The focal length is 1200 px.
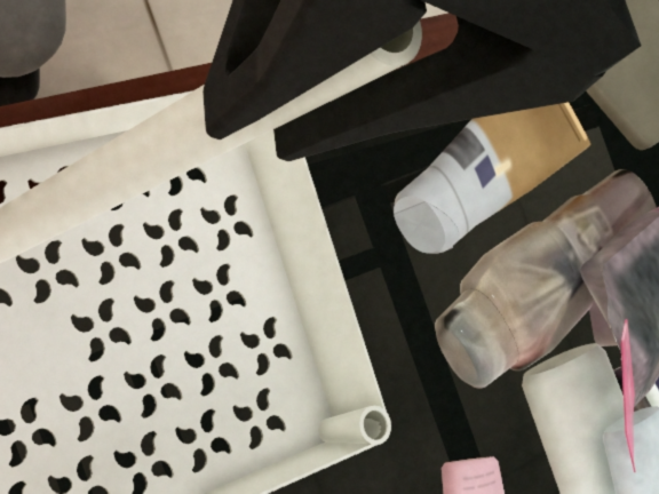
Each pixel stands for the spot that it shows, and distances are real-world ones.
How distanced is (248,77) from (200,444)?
35.9cm

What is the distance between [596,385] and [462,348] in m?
0.093

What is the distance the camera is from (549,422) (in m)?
0.691

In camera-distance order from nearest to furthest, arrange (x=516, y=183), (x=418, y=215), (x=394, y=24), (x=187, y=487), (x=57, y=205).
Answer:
(x=394, y=24)
(x=57, y=205)
(x=187, y=487)
(x=418, y=215)
(x=516, y=183)

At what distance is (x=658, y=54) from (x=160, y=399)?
454 millimetres

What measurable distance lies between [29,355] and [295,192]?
154mm

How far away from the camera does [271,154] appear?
23.88 inches

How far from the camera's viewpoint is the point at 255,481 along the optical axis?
1.852ft

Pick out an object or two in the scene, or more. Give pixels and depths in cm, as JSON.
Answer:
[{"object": "white gold tube", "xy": [491, 175], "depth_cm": 69.4}, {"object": "white perforated tray", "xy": [286, 204], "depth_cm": 60.7}]

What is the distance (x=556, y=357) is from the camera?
2.377 ft

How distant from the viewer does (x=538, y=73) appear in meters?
0.216

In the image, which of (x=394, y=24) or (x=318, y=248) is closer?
(x=394, y=24)

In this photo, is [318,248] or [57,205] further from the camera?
[318,248]

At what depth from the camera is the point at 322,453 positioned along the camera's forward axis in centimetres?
58.8

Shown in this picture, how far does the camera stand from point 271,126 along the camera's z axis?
0.872 feet

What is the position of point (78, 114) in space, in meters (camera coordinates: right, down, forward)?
(-0.110, -0.058, 0.525)

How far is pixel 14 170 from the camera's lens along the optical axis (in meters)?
0.546

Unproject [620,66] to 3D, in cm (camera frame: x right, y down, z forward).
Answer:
(19.5, -12.1, 80.8)
